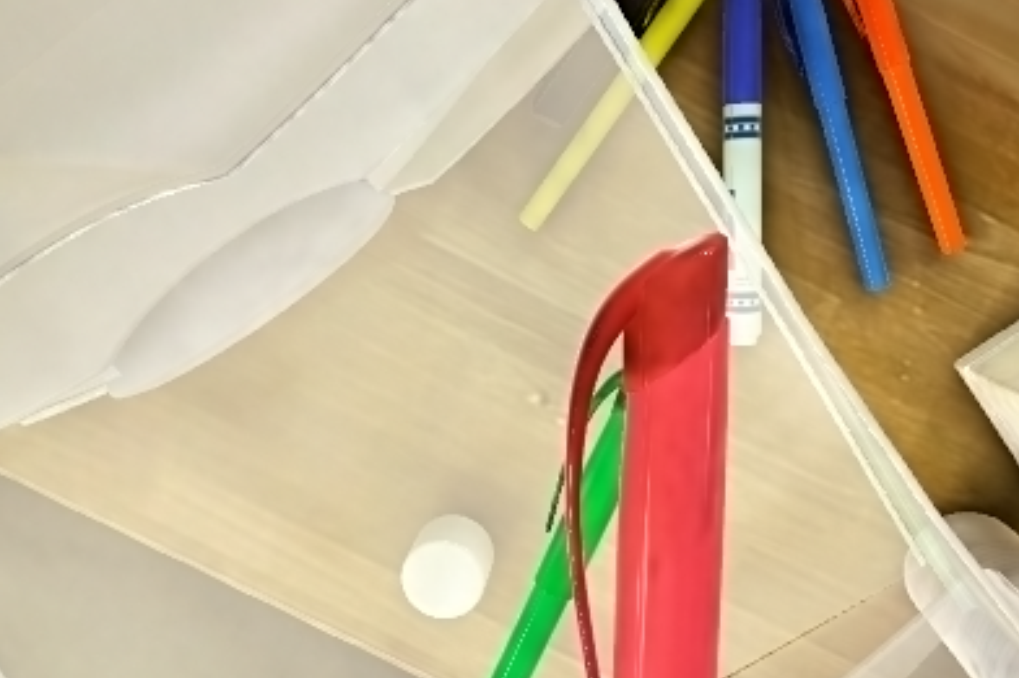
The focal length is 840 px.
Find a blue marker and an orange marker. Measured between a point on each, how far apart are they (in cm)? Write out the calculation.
Blue marker: at (864, 224), depth ≈ 32.3 cm
Orange marker: at (937, 196), depth ≈ 32.0 cm
Offset across the image ≈ 2.9 cm
Depth offset = 32.3 − 32.0 = 0.3 cm
Total distance = √(offset across the image² + depth offset²) = √(2.9² + 0.3²) = 2.9 cm
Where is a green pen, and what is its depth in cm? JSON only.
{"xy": [539, 611], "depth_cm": 20.4}
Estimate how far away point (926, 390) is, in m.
0.342
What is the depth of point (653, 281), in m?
0.082
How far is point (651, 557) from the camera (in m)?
0.085
